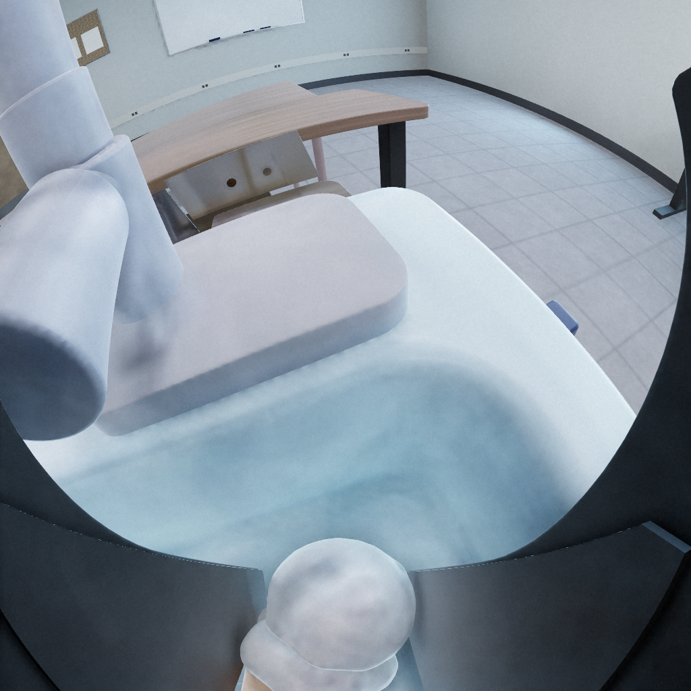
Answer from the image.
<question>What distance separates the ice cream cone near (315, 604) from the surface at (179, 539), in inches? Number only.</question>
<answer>2.4</answer>
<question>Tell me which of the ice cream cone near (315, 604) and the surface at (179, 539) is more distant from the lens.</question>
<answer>surface at (179, 539)</answer>
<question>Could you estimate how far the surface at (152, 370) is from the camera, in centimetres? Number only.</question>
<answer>6.4</answer>
